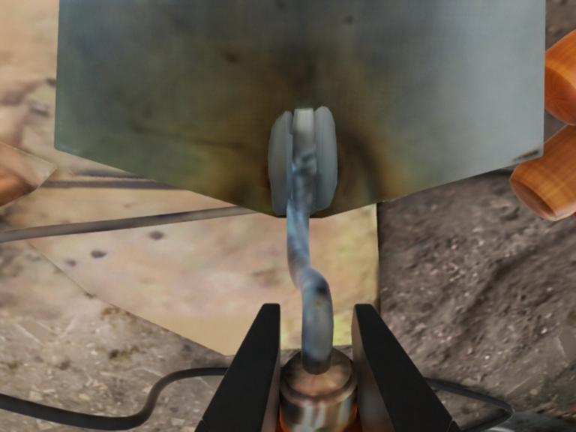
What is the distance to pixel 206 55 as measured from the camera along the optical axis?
117mm

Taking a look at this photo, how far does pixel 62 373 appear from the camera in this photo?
35.7 centimetres

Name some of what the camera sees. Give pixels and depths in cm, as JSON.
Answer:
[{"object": "black cord", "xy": [121, 423], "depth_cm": 22.9}]

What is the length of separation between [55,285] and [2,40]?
0.517 ft

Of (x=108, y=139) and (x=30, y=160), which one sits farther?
(x=30, y=160)

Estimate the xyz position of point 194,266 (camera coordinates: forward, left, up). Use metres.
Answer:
(0.306, 0.060, -0.032)

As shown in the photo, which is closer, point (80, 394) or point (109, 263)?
point (109, 263)

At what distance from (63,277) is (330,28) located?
26.8cm

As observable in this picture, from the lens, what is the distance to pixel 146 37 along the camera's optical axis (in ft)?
0.373

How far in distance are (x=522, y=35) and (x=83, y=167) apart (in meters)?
0.228

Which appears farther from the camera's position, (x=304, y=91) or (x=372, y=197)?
(x=372, y=197)

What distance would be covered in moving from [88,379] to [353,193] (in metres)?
0.307

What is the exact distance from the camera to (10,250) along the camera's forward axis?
0.982 ft

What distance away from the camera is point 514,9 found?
0.110 m

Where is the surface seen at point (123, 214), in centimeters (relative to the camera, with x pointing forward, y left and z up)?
(28.2, 9.8, 0.1)

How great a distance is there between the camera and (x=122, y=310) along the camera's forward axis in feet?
1.081

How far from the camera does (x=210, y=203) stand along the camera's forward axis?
0.921 feet

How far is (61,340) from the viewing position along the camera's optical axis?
34.1 centimetres
